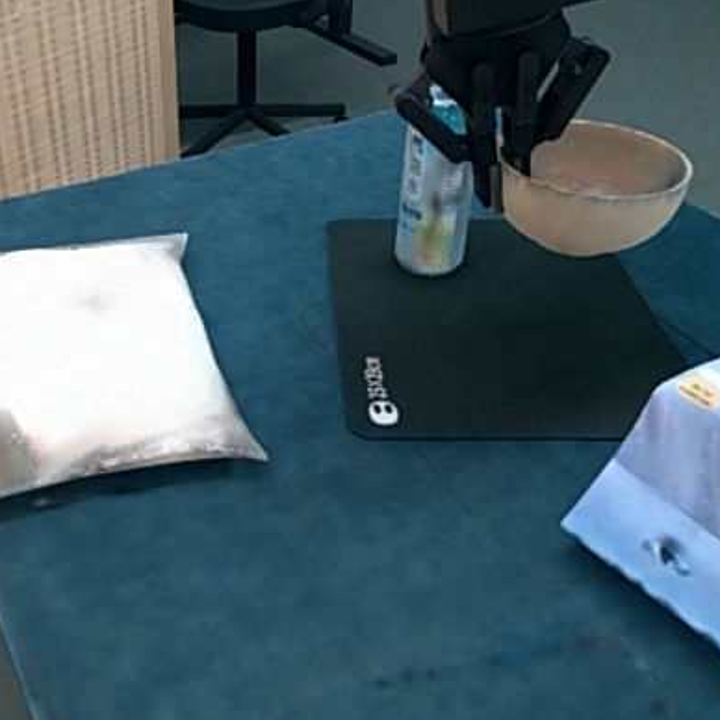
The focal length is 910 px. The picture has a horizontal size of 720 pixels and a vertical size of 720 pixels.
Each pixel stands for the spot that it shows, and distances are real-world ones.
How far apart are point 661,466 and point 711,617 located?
0.076m

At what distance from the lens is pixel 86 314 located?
23.35 inches

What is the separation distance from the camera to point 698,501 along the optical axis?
48.7cm

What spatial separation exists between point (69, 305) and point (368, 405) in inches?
8.43

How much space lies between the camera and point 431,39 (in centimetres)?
51.6

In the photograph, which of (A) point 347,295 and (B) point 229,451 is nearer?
(B) point 229,451

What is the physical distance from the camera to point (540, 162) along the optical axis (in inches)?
25.39

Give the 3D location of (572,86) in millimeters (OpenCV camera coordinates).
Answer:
(122, -160, 545)

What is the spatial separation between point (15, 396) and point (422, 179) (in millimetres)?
347

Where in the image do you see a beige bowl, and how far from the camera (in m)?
(635, 193), 0.631 m

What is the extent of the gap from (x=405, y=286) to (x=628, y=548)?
308 mm

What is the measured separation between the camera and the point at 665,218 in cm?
57.0

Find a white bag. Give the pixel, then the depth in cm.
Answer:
(45, 379), 54.2 cm

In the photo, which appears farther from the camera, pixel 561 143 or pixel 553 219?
pixel 561 143

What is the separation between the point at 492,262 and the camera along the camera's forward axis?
0.783 metres

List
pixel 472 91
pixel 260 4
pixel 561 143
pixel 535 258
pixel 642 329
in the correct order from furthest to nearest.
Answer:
pixel 260 4, pixel 535 258, pixel 642 329, pixel 561 143, pixel 472 91

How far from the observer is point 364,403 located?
0.621 metres

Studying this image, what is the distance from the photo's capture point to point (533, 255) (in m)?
0.797

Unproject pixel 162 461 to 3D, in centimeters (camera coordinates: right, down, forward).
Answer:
(-12.0, 6.1, 54.3)
